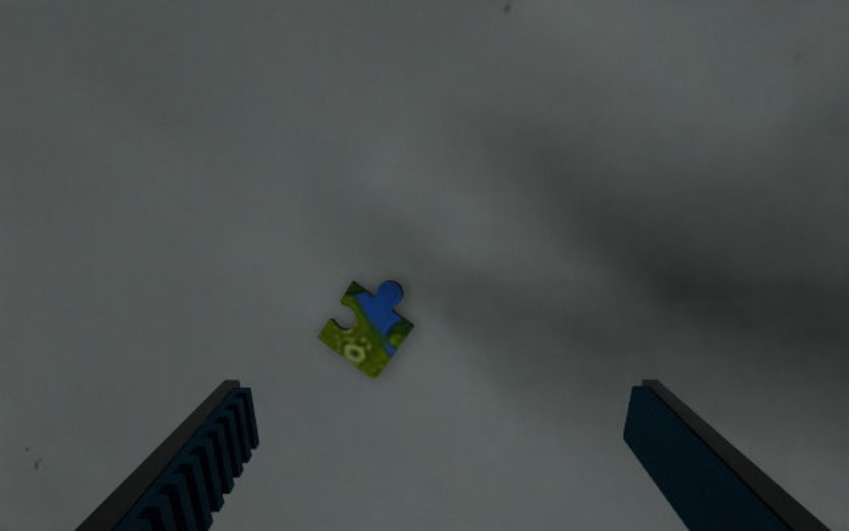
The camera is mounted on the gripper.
> how far do my fingers have to go to hit pixel (845, 227), each way
(in mm)
168 mm to the right, then 33 mm up, then 69 mm forward
> how far do my fingers have to go to hit pixel (597, 4), each way
(in mm)
69 mm to the right, then 123 mm up, then 101 mm forward
> how far do my fingers have to go to hit pixel (162, 145), each way
(in mm)
160 mm to the left, then 69 mm up, then 148 mm forward
